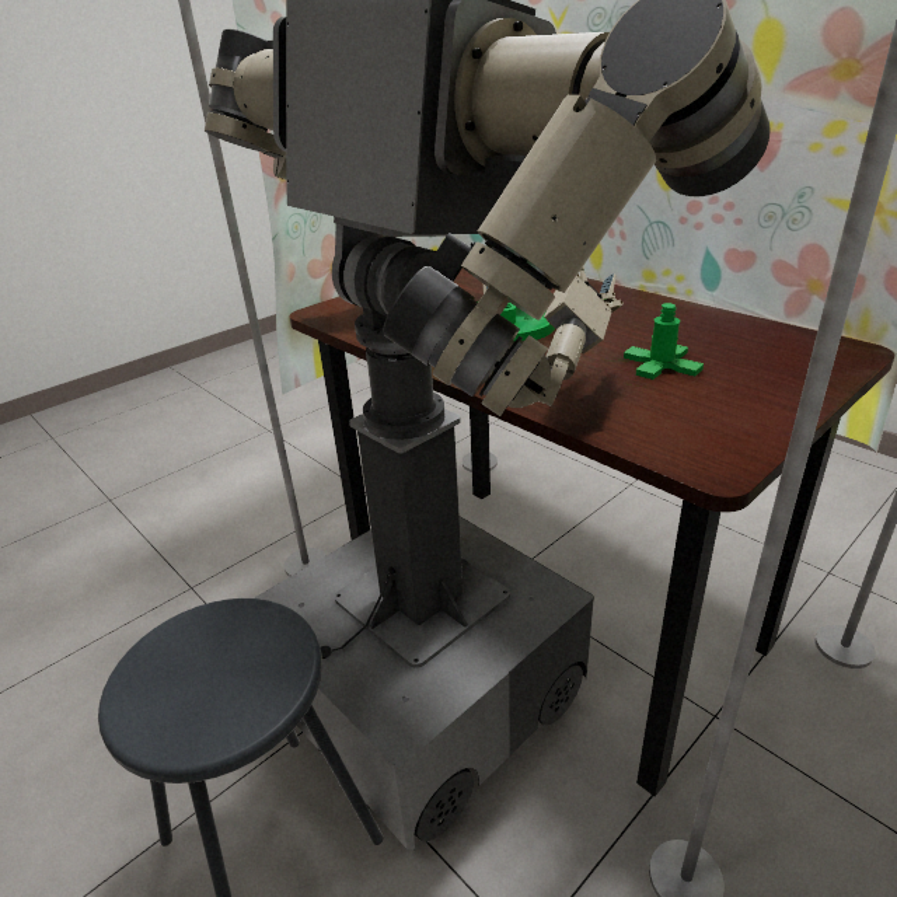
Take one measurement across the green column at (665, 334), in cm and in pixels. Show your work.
Real size ≈ 9.9 cm
Opposite edges: (662, 361), (669, 302)
Apparent size = √((669 − 662)² + (361 − 302)²) = 59 px
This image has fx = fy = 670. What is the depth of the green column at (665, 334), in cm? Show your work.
Depth = focal length × real size / apparent size = 670 × 9.9 / 59 = 112.4 cm
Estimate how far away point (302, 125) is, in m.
0.920
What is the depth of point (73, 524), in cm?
210.1
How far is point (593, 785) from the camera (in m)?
1.293
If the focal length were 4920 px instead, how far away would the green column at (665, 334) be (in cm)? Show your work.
Depth = focal length × real size / apparent size = 4920 × 9.9 / 59 = 825.6 cm
